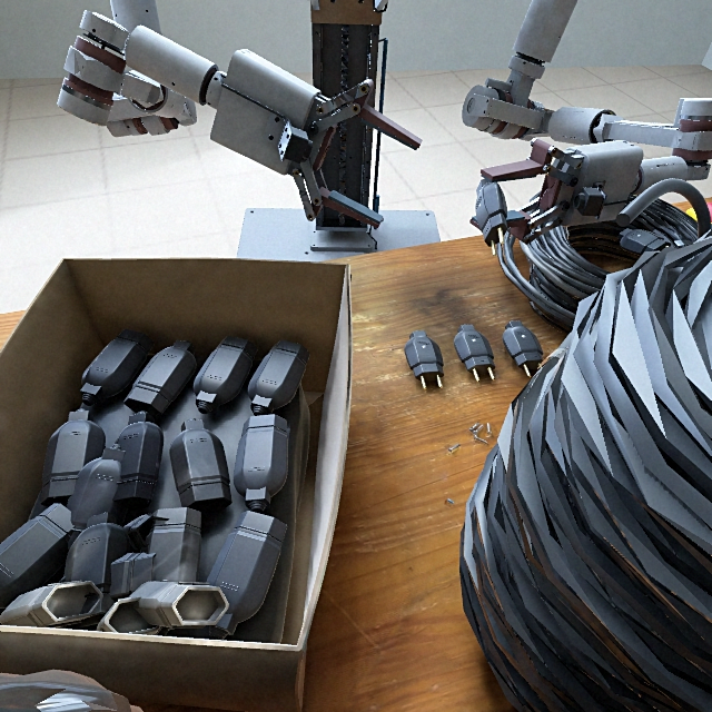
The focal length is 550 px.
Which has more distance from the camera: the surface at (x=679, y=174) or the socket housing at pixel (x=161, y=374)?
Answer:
It would be the surface at (x=679, y=174).
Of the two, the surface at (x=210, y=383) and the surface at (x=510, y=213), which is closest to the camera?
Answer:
The surface at (x=210, y=383) sits closer.
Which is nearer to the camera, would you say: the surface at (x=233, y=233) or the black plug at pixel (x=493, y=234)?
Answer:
The nearer one is the black plug at pixel (x=493, y=234).
